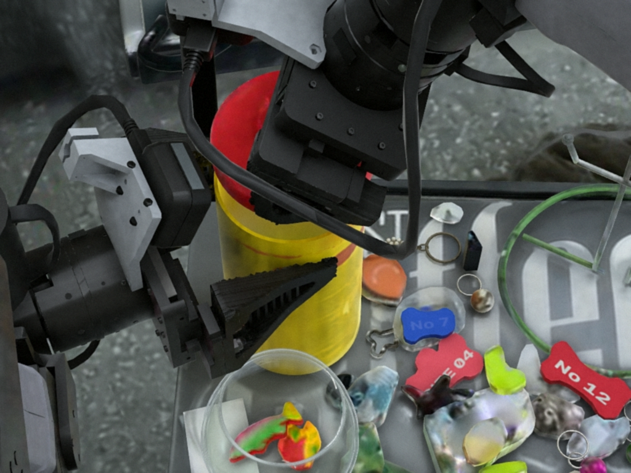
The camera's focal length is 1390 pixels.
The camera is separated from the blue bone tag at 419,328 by 86.5 cm.
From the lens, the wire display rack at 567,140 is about 78.3 cm away.
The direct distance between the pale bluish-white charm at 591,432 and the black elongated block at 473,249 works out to 13.4 cm.
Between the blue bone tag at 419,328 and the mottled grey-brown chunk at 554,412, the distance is 9.7 cm.
